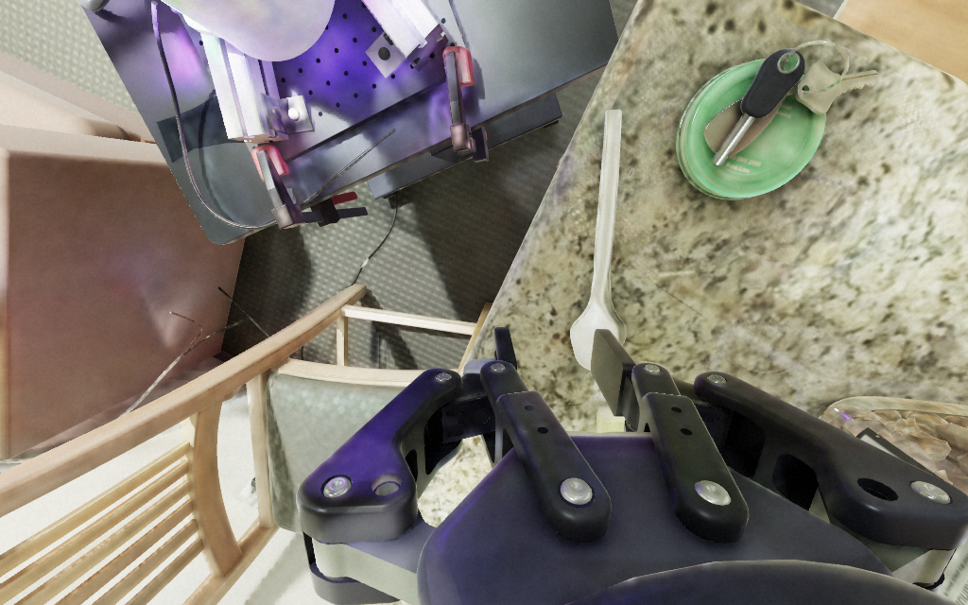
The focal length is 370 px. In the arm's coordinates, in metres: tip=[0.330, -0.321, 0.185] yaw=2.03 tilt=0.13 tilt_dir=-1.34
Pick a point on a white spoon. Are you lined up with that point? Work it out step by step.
White spoon: at (602, 305)
Spot straight below the gripper: (543, 295)
Error right in the image ≈ 0.038 m
Error up in the image ≈ -0.003 m
Image right, in the arm's axes = (cos(yaw), sin(yaw)) = (cos(2.03), sin(2.03)) = (-0.443, 0.896)
Image up, in the arm's axes = (-sin(yaw), cos(yaw)) = (-0.896, -0.443)
Move = error right * image right + error up * image up = 0.038 * (-0.443, 0.896) + (-0.003) * (-0.896, -0.443) = (-0.014, 0.035) m
Goal = tip + move = (0.330, -0.321) + (-0.014, 0.035) = (0.316, -0.286) m
Length of the move = sqrt((-0.014)^2 + 0.035^2) = 0.038 m
Lined up (within 0.02 m)? 0.038 >= 0.02, so no
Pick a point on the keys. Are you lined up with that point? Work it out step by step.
Keys: at (822, 83)
Spot straight below the gripper: (543, 295)
Error right in the image ≈ 0.133 m
Error up in the image ≈ 0.123 m
Image right, in the arm's axes = (cos(yaw), sin(yaw)) = (cos(2.03), sin(2.03)) = (-0.443, 0.896)
Image up, in the arm's axes = (-sin(yaw), cos(yaw)) = (-0.896, -0.443)
Move = error right * image right + error up * image up = 0.133 * (-0.443, 0.896) + 0.123 * (-0.896, -0.443) = (-0.169, 0.065) m
Goal = tip + move = (0.330, -0.321) + (-0.169, 0.065) = (0.161, -0.256) m
Length of the move = sqrt((-0.169)^2 + 0.065^2) = 0.181 m
Lined up (within 0.02 m)? 0.181 >= 0.02, so no
